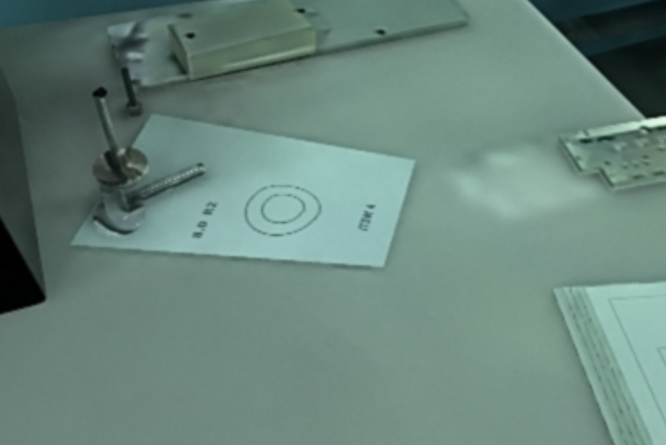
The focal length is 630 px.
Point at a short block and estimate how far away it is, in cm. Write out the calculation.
Location: (285, 24)
Opposite edges: (174, 53), (310, 23)
Apparent size = sqrt((310 - 174)^2 + (53 - 23)^2) = 139 px
Real size ≈ 11.3 cm
Distance from the camera = focal length * real size / apparent size = 630 * 11.3 / 139 = 51.2 cm
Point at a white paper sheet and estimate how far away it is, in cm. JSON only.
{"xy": [340, 197], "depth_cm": 44.5}
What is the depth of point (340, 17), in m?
0.571
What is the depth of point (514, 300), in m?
0.401
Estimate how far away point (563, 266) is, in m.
0.420
